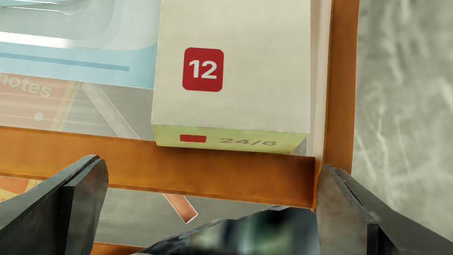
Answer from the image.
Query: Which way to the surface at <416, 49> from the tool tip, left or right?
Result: right
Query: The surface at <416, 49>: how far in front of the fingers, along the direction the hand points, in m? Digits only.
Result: 0.198
